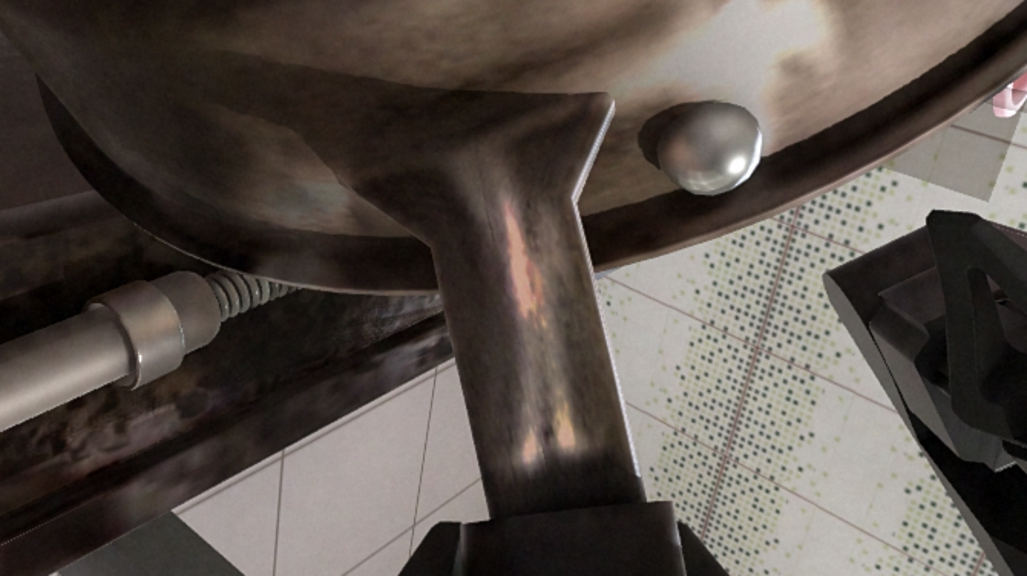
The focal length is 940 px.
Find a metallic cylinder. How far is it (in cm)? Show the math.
Location: (149, 328)
Edges: (119, 288), (156, 378)
Size in pixels = √((156 - 119)² + (378 - 288)²) = 97 px
True size ≈ 2.7 cm
Distance from the camera = focal length · true size / size in pixels = 940 · 2.7 / 97 = 26.2 cm
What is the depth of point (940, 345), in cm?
47.4
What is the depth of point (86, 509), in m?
0.279
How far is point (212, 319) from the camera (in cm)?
26.8
